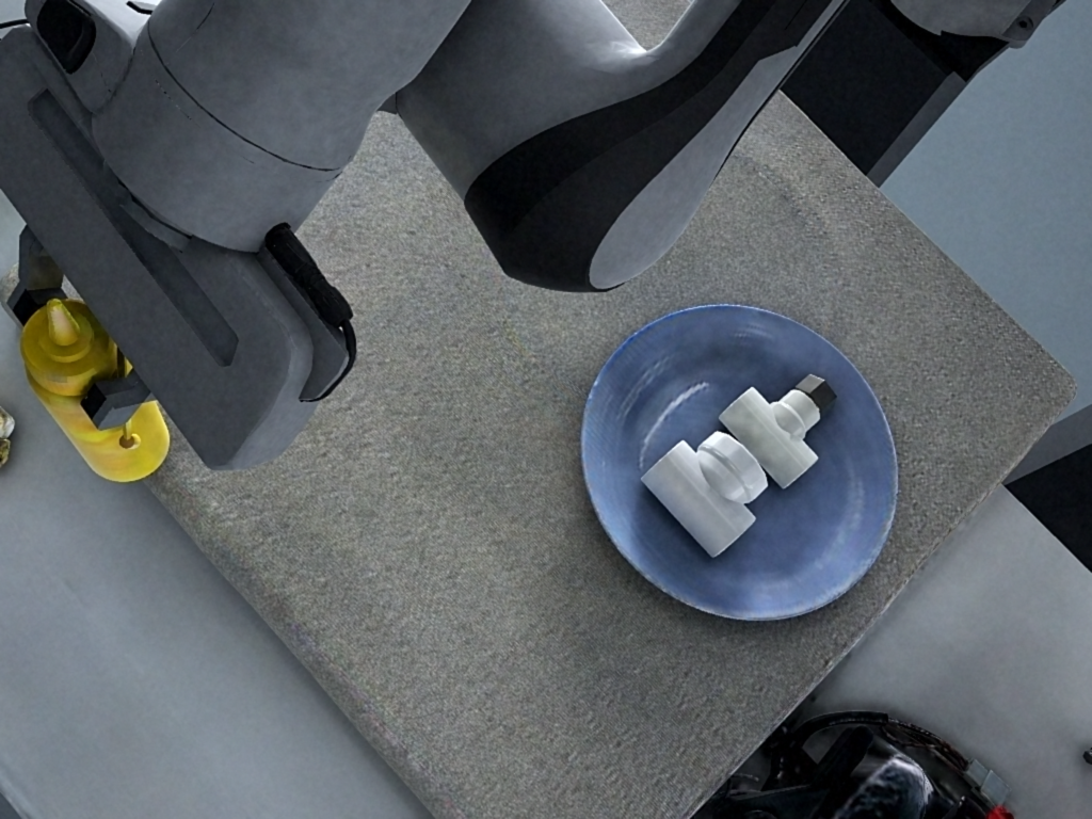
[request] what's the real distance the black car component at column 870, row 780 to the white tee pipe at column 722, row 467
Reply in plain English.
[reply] A straight line from the black car component at column 870, row 780 to the white tee pipe at column 722, row 467 would be 0.201 meters long.
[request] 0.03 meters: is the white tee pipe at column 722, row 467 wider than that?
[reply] Yes.
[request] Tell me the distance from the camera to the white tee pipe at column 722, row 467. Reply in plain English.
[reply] The white tee pipe at column 722, row 467 appears at a camera distance of 0.643 meters.
